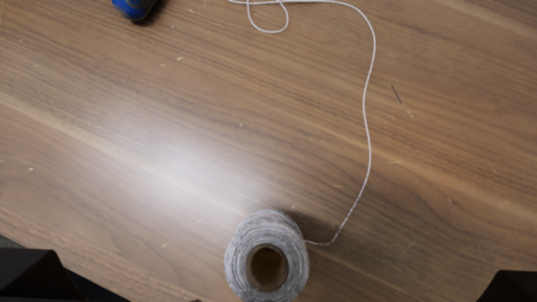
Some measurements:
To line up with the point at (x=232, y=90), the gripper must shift left.
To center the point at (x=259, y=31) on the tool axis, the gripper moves 1 inch to the left and 6 inches up.
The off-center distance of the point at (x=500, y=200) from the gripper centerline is 8 inches to the right.
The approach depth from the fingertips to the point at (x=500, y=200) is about 5 inches.
